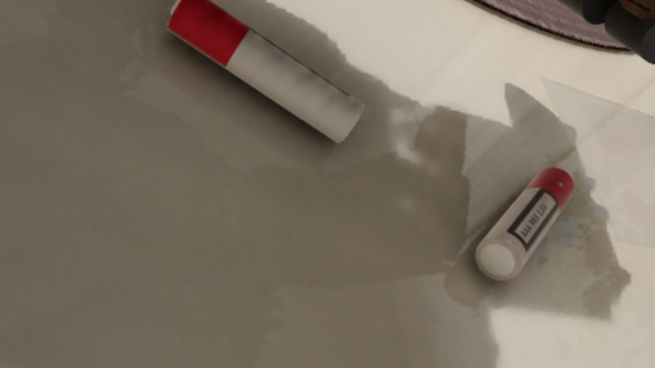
Straight-line distance, pixel [228, 52] to the clear plastic sheet near [618, 149]?
A: 31 cm
B: 14 cm
B: 14 cm
How far from the camera would you say the clear plastic sheet near [618, 149] is?
A: 23 cm
B: 8 cm
C: 14 cm
A: 23 cm
Next, the distance between pixel [252, 43] and pixel [525, 221].
A: 10 cm
B: 14 cm
C: 20 cm
D: 7 cm
D: 7 cm
Looking at this photo, what's the depth of pixel [265, 54]?
A: 10 cm
B: 23 cm
C: 15 cm
C: 15 cm
How far from the camera would you say pixel [476, 256] is?
A: 25 cm
B: 16 cm
B: 16 cm
Hey, which is nearer the camera, pixel [551, 200] or pixel [252, 43]?
A: pixel [551, 200]
B: pixel [252, 43]
B: pixel [252, 43]
Need depth of pixel [203, 17] from the camera.
A: 9 cm
B: 15 cm
C: 6 cm
B: 15 cm
